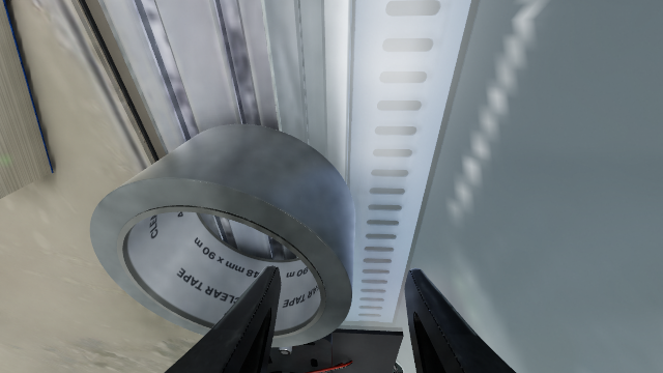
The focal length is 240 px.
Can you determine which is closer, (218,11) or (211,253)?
(218,11)

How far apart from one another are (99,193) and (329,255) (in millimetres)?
136

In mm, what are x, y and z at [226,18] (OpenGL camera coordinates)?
(-39, 63, -91)

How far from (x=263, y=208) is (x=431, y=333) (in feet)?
0.199

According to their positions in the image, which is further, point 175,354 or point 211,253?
point 175,354

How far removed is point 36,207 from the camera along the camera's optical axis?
13.9 centimetres

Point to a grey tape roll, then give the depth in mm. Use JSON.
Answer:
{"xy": [300, 213], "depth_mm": 73}

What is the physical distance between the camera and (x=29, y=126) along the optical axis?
104 millimetres

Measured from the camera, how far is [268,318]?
0.088m

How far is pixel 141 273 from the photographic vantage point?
0.332 feet

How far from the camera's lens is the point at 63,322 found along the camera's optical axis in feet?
0.713

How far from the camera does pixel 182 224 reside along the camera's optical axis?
4.90 inches

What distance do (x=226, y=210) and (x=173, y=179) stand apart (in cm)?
1.6

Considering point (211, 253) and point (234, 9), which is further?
point (211, 253)

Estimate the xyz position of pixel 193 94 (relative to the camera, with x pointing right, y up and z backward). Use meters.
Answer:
(-0.058, 0.038, -0.101)

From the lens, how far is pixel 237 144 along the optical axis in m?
0.087

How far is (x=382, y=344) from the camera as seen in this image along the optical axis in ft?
0.662

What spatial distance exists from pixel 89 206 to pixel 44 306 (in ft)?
0.495
